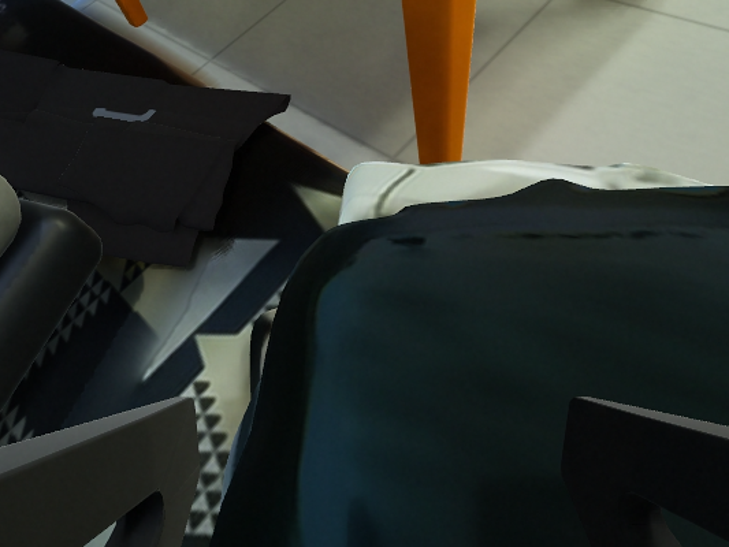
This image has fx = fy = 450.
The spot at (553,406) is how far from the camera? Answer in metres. 0.190 metres.
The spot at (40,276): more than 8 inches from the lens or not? Yes.
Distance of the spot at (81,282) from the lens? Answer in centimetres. 37.8 centimetres.
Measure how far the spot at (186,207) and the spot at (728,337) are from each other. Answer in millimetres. 445 millimetres.
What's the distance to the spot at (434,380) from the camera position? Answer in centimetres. 19.1 centimetres.
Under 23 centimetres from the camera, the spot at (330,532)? Yes.
